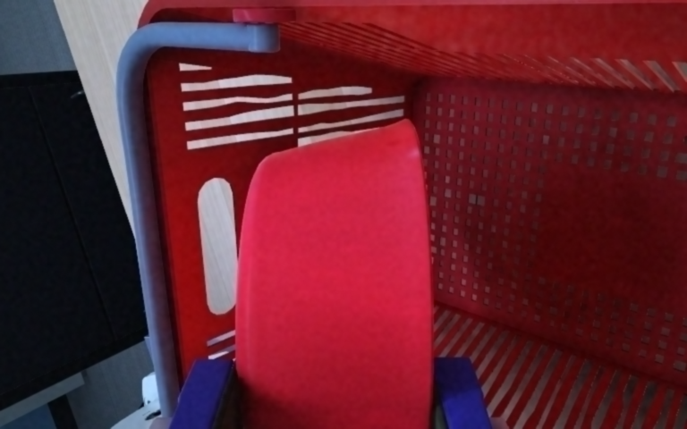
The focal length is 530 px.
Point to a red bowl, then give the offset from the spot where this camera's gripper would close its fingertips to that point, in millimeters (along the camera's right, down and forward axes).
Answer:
[346,264], offset (4, -34, -17)

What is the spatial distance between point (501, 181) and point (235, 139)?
0.20 m

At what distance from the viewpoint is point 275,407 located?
0.13m

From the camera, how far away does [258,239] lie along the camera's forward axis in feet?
0.44

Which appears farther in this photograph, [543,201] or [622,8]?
[543,201]

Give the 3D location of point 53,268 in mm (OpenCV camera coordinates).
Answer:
(-361, 67, 666)

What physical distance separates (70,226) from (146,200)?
56.7 centimetres

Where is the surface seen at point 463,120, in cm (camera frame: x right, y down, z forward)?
(6.0, -4.7, 26.8)

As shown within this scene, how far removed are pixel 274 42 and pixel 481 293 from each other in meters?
0.20

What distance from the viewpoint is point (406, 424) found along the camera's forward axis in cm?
12.2

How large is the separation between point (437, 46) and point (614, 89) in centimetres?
9.7

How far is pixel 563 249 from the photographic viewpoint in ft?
0.83

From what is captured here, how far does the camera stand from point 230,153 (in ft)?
0.70

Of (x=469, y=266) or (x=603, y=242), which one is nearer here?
(x=603, y=242)

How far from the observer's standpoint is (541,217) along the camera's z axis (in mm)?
257

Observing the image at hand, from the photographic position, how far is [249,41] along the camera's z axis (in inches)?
5.41

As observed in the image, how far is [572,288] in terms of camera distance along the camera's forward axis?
0.26 m

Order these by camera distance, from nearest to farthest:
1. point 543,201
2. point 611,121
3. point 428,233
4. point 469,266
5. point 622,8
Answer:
1. point 622,8
2. point 428,233
3. point 611,121
4. point 543,201
5. point 469,266

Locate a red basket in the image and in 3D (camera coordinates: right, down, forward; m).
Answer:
(607, 224), at (0.118, 0.005, 0.239)
